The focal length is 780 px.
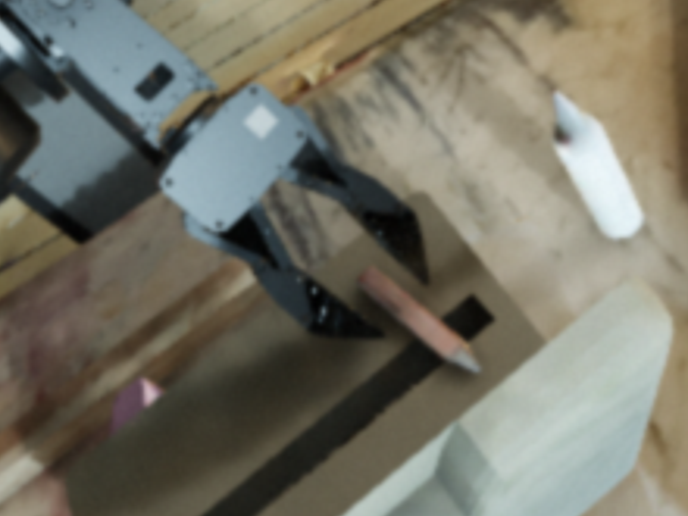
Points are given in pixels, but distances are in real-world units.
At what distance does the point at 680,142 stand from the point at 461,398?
0.894ft

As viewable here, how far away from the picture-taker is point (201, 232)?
1.488ft

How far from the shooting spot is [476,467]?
0.684ft

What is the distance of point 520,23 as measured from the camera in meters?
0.723

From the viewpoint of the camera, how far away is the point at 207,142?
0.428 meters

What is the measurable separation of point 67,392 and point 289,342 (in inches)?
9.64

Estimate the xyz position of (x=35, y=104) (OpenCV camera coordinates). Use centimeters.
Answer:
(-30.9, -15.9, 82.7)

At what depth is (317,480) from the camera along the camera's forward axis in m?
0.492

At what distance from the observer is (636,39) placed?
644 mm

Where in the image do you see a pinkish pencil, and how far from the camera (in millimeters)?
[461, 358], 479 millimeters

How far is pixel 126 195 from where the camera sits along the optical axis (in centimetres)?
93.5

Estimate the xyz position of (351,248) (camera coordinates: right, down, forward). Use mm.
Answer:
(8, -8, 580)

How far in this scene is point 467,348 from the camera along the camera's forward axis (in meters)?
0.481
